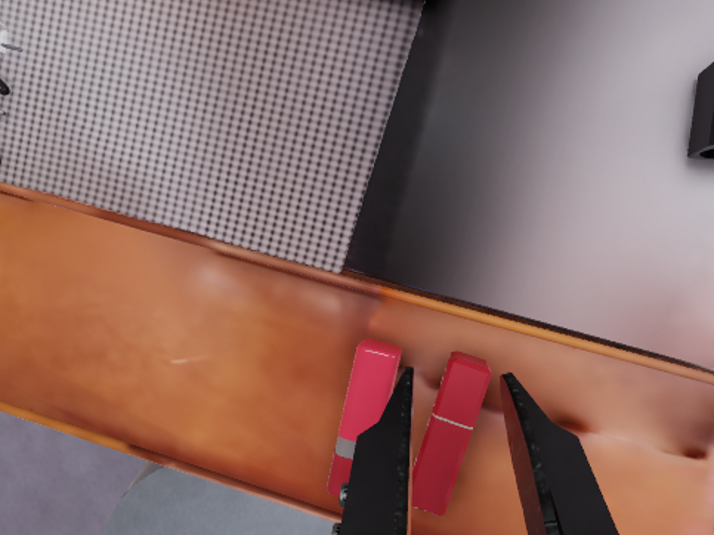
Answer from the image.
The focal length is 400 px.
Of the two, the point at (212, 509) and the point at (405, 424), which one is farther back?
The point at (212, 509)
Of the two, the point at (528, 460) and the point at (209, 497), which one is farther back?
The point at (209, 497)
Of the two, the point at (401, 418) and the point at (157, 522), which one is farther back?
The point at (157, 522)
